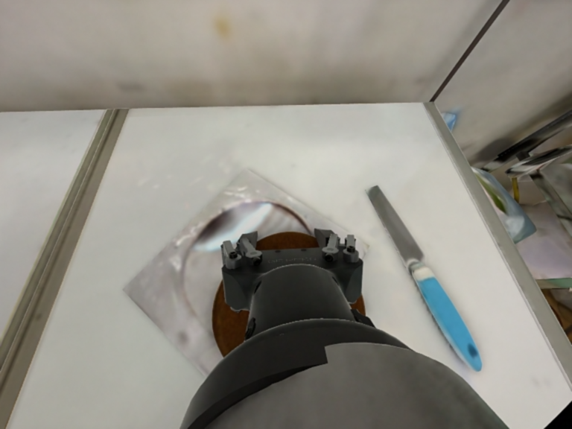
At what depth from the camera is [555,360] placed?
7.76 inches

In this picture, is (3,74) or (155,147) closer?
(155,147)

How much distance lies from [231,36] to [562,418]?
0.424m

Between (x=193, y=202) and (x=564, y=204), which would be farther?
(x=564, y=204)

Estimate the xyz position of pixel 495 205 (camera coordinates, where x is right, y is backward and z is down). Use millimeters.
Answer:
(476, -419, -21)

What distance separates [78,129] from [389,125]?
1.765 feet

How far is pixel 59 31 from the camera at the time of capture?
0.281 meters

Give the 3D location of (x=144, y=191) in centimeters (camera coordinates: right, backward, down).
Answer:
(-20.7, -26.9, -3.4)

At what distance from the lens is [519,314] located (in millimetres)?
213

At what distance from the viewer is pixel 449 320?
198 mm

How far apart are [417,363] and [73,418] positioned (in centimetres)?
30.8

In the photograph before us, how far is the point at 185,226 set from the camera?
24.9 cm

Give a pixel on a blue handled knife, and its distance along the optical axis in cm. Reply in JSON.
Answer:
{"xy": [460, 337], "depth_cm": 19.2}

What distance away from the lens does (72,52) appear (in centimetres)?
30.5

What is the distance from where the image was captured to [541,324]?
8.25 inches

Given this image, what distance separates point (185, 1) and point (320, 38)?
0.203 metres

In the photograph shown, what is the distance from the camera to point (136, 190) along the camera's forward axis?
10.59 inches

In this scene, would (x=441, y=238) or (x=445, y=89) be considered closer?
(x=441, y=238)
